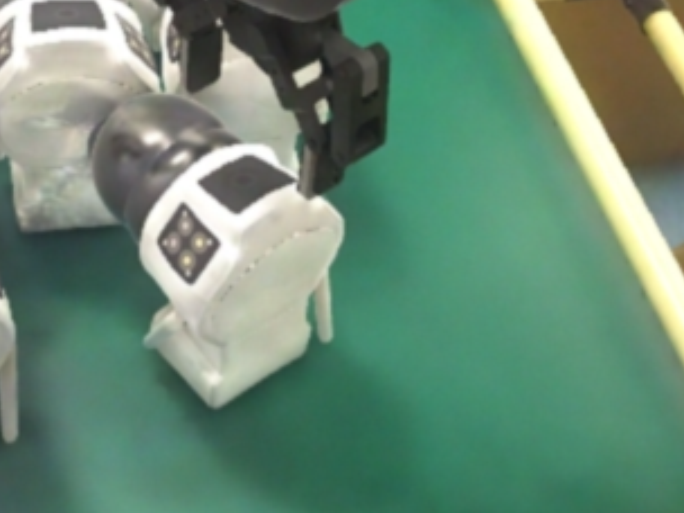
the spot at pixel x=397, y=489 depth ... 84 centimetres
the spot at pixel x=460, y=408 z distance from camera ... 88 centimetres
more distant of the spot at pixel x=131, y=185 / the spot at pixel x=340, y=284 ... the spot at pixel x=340, y=284
